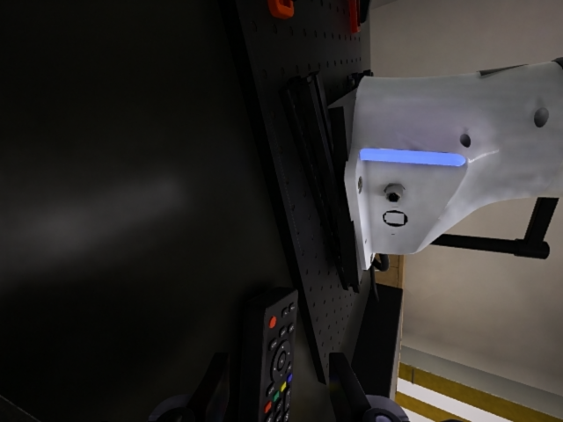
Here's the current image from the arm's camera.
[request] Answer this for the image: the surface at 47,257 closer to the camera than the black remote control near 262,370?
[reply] yep
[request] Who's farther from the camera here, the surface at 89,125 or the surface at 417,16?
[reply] the surface at 417,16
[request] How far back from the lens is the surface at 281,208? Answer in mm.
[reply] 189 mm
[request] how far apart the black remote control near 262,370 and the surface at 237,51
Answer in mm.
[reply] 204 mm
